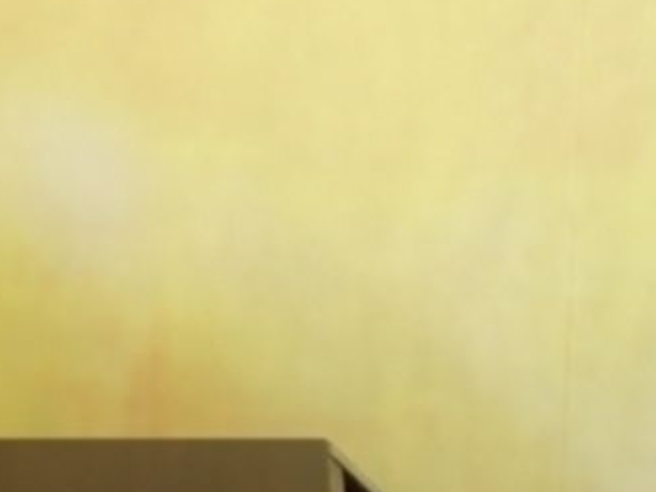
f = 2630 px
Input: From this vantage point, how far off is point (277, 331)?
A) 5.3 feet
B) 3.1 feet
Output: A) 5.3 feet
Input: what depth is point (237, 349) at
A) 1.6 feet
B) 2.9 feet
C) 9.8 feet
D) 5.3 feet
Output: D) 5.3 feet
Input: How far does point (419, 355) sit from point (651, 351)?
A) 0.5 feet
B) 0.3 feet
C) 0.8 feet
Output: A) 0.5 feet
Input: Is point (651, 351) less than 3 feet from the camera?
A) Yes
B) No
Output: B) No
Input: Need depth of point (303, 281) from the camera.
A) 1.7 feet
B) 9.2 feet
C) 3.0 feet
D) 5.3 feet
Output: D) 5.3 feet
